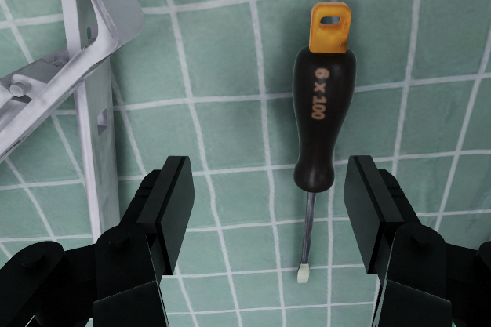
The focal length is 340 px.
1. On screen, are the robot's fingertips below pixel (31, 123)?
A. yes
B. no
A
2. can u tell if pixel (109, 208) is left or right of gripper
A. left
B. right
A
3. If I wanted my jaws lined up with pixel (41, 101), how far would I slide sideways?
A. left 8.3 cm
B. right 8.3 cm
A
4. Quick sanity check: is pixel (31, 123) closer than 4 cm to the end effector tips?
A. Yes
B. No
B
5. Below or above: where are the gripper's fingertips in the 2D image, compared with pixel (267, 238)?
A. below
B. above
B
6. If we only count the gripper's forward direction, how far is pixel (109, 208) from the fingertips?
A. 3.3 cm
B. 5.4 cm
B
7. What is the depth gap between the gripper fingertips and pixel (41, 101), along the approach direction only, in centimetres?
1.2 cm.
